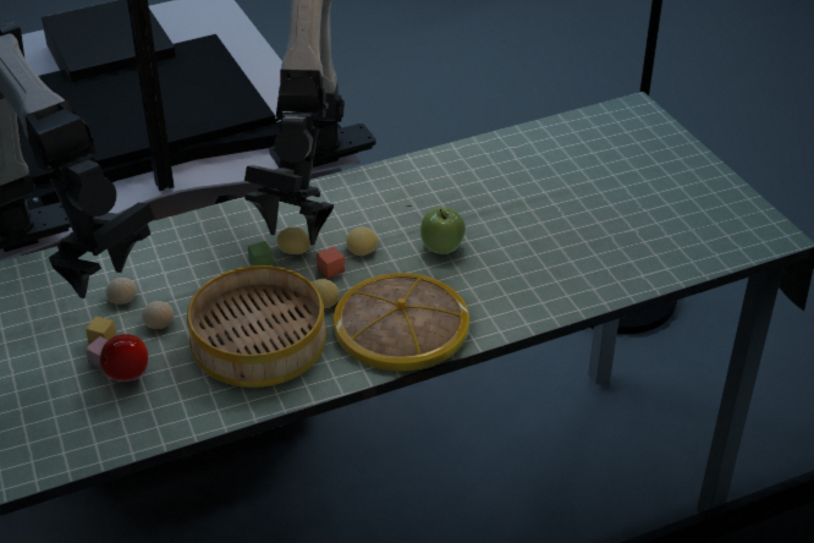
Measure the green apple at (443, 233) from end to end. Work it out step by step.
Physical size ≈ 8.3 cm
Edge pixels: (443, 206), (443, 254)
Size in the image = 254 - 206 = 48 px
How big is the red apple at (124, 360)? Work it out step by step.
Physical size ≈ 7.3 cm
Edge pixels: (124, 333), (124, 381)
Size in the image = 381 - 333 = 48 px
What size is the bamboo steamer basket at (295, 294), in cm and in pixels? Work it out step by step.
Physical size ≈ 21.0 cm
Edge pixels: (189, 333), (323, 318)
Size in the image = √((323 - 189)² + (333 - 318)²) = 135 px
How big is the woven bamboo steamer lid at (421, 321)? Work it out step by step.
Physical size ≈ 21.8 cm
Edge pixels: (333, 321), (469, 321)
Size in the image = 469 - 333 = 136 px
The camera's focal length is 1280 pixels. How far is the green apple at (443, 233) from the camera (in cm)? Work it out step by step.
Distance from the camera = focal length × physical size / size in the image = 1280 × 8.3 / 48 = 221.3 cm
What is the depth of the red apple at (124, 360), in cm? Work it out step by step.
Distance from the camera = focal length × physical size / size in the image = 1280 × 7.3 / 48 = 194.7 cm
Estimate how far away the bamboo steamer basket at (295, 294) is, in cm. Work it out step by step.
Distance from the camera = focal length × physical size / size in the image = 1280 × 21.0 / 135 = 199.1 cm
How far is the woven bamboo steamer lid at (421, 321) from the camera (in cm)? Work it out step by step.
Distance from the camera = focal length × physical size / size in the image = 1280 × 21.8 / 136 = 205.2 cm
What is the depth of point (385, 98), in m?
4.010
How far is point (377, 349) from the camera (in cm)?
201.7
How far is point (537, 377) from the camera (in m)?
3.042
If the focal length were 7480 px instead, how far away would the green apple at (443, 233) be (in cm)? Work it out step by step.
Distance from the camera = focal length × physical size / size in the image = 7480 × 8.3 / 48 = 1293.4 cm
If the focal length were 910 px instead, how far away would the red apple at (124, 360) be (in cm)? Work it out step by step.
Distance from the camera = focal length × physical size / size in the image = 910 × 7.3 / 48 = 138.4 cm
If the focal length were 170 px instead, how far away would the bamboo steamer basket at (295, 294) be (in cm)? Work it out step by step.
Distance from the camera = focal length × physical size / size in the image = 170 × 21.0 / 135 = 26.4 cm
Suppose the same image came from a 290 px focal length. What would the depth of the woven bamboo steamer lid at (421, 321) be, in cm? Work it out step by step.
Distance from the camera = focal length × physical size / size in the image = 290 × 21.8 / 136 = 46.5 cm
